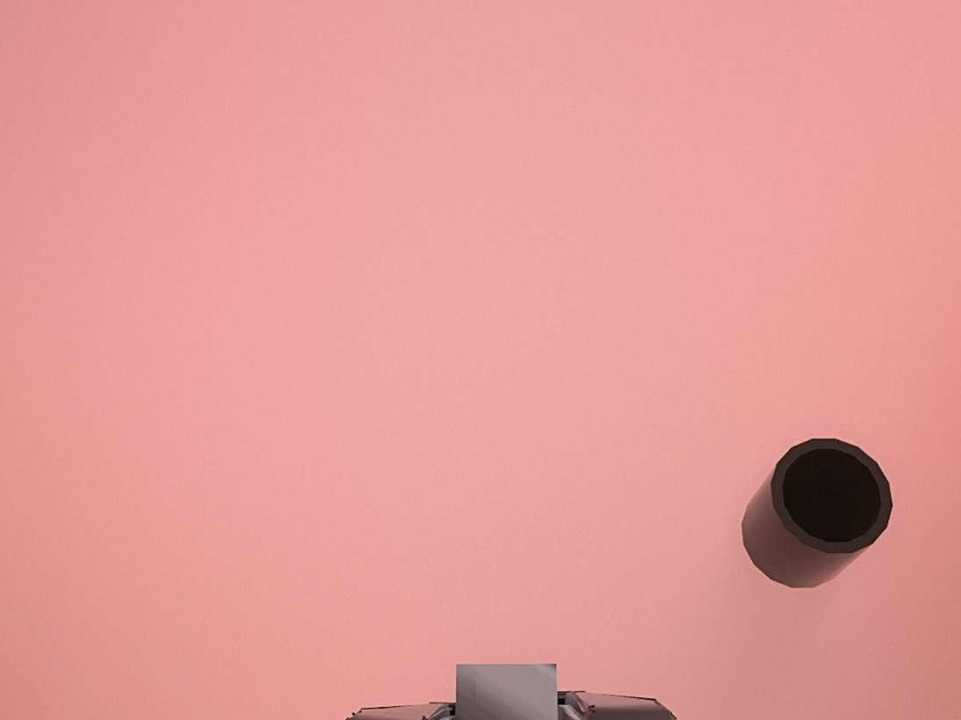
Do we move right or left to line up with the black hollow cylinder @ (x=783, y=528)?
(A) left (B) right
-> (B) right
